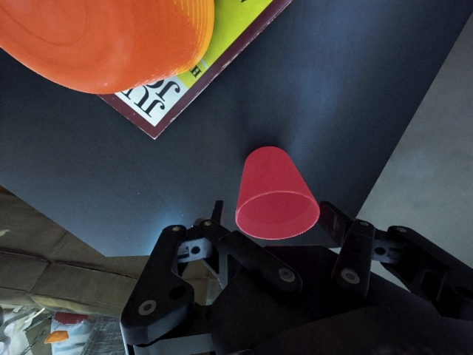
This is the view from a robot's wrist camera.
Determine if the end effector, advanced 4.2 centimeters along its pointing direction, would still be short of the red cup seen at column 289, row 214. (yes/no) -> No
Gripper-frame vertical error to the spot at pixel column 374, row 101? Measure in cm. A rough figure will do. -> Up: 10 centimeters
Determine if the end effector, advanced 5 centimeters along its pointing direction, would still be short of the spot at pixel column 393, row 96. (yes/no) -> No
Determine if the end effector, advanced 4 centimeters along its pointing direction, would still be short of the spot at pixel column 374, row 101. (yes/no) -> No
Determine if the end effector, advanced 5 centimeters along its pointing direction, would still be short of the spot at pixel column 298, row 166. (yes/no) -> Yes
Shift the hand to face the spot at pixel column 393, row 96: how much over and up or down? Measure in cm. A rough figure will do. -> Right: 12 centimeters; up: 10 centimeters
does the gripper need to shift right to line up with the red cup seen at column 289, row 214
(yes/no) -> Yes
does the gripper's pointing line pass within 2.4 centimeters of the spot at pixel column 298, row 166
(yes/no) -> No
